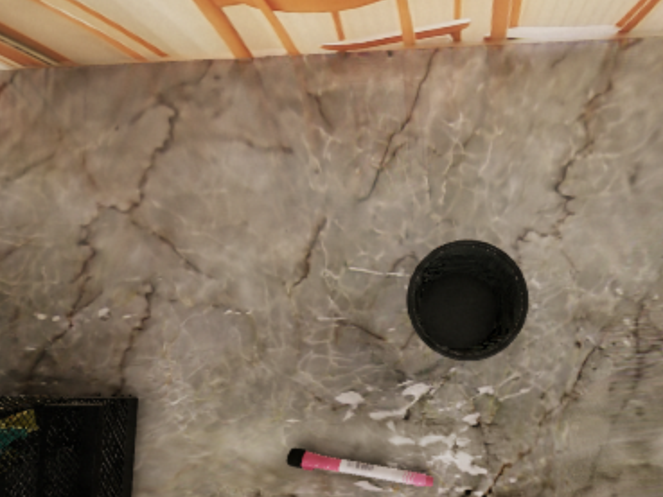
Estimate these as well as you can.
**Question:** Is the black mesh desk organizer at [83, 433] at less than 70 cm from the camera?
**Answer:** Yes

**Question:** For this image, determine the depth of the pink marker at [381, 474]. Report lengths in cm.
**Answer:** It's 28.8 cm away.

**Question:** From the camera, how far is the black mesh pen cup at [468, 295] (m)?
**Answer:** Around 0.317 m.

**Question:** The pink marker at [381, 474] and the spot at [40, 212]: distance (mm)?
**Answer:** That's roughly 448 mm.

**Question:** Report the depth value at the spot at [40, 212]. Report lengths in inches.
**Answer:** I'd say 18.9 in.

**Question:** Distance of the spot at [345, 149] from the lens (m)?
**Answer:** Somewhere near 0.398 m.

